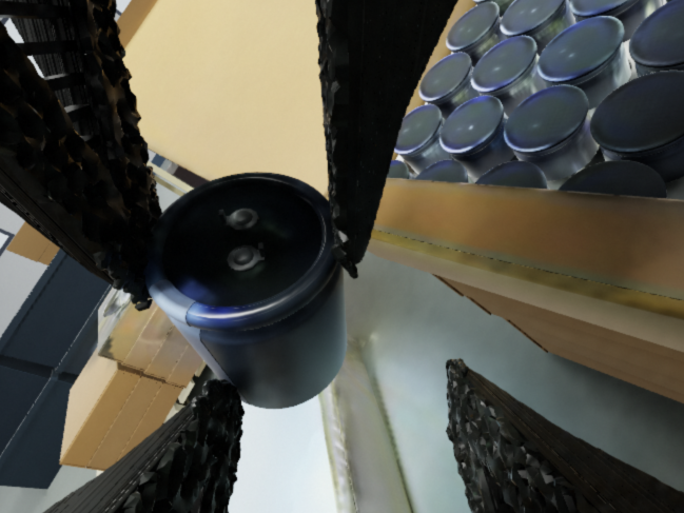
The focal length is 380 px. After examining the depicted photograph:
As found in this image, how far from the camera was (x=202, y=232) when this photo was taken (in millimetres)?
77

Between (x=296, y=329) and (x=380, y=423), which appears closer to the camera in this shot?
(x=296, y=329)

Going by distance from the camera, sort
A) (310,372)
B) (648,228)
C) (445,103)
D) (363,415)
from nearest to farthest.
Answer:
(310,372), (648,228), (445,103), (363,415)

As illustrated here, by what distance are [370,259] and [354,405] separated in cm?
39.5

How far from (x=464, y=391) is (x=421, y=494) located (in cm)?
62.7

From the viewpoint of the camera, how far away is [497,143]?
21.7 cm

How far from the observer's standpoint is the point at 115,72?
6.9 centimetres

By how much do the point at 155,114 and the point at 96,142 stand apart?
1.339ft

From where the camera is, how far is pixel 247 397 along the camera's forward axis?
0.097 metres

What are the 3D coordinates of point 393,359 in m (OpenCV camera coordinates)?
(0.105, 0.208, 0.768)

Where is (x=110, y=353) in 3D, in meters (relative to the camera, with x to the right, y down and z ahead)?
(-0.673, 0.282, 1.138)

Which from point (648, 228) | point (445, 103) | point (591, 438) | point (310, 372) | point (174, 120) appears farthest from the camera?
point (591, 438)

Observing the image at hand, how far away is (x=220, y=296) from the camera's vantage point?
68 millimetres

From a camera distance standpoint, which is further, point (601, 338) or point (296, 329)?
point (601, 338)

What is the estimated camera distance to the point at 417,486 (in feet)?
1.989

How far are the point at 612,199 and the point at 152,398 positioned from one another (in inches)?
54.32

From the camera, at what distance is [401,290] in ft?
2.783

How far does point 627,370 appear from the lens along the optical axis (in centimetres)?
39.7

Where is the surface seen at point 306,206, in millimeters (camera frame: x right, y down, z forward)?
(-7, -10, 81)

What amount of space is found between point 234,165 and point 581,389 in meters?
0.520

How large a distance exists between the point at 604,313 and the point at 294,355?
0.453 feet

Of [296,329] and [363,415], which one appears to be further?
[363,415]

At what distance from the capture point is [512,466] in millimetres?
59
